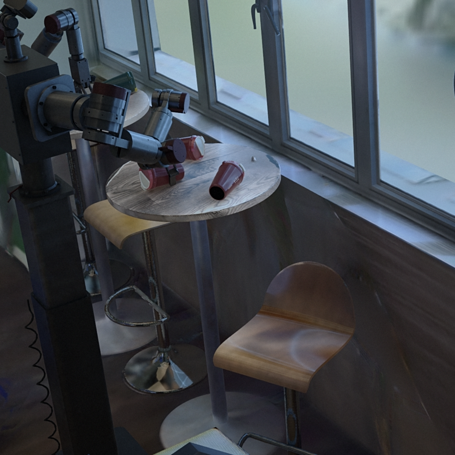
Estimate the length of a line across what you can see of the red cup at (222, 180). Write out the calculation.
Real size ≈ 7.7 cm
Edge pixels: (215, 174), (233, 190)
Size in the image = √((233 - 215)² + (190 - 174)²) = 24 px
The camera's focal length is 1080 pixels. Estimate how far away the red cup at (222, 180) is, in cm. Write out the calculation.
Distance from the camera = focal length · real size / size in the image = 1080 · 7.7 / 24 = 346.5 cm
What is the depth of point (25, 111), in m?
3.096
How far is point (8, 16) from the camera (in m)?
3.114
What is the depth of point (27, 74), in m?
3.081
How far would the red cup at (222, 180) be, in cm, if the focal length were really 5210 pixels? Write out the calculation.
Distance from the camera = focal length · real size / size in the image = 5210 · 7.7 / 24 = 1671.5 cm
